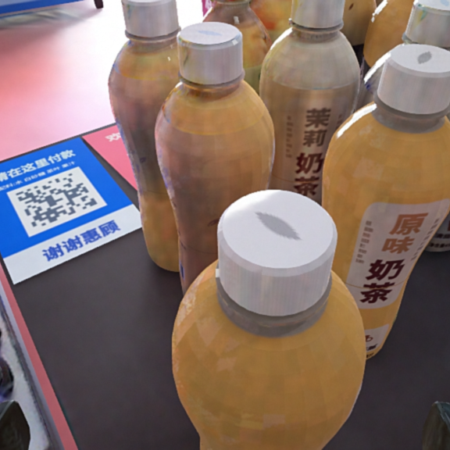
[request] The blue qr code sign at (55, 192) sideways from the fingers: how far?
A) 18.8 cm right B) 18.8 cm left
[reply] B
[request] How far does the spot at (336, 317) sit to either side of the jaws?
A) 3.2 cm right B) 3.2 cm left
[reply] A
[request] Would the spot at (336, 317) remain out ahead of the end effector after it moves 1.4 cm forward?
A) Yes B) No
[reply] A
